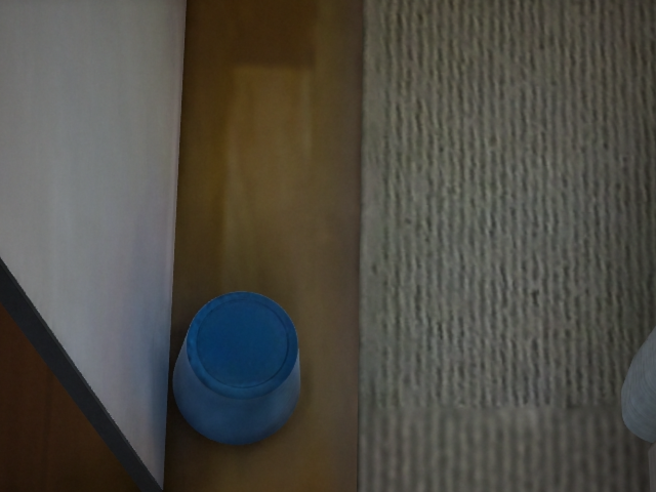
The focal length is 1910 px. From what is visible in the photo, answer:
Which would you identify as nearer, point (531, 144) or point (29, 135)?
point (29, 135)

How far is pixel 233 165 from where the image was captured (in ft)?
3.812

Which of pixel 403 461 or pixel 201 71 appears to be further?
pixel 201 71

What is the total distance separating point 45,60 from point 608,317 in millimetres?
479

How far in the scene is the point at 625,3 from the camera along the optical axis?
121.1 centimetres

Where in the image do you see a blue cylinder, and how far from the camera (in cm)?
[261, 377], 103.3 cm

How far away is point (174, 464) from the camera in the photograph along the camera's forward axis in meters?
1.100

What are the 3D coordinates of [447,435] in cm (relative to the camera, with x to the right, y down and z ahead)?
(7.0, 11.0, 111.3)

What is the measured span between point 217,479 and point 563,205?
26.9cm

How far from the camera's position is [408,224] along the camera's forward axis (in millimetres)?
1152

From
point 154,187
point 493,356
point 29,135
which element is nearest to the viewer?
point 29,135

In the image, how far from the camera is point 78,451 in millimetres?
1099

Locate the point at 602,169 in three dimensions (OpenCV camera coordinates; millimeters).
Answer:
(169, -47, 1174)

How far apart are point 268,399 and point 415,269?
0.491 feet

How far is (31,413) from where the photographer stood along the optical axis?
3.621ft

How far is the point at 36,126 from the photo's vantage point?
758mm

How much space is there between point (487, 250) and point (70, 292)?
38.9cm

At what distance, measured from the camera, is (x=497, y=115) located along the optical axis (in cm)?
118.0
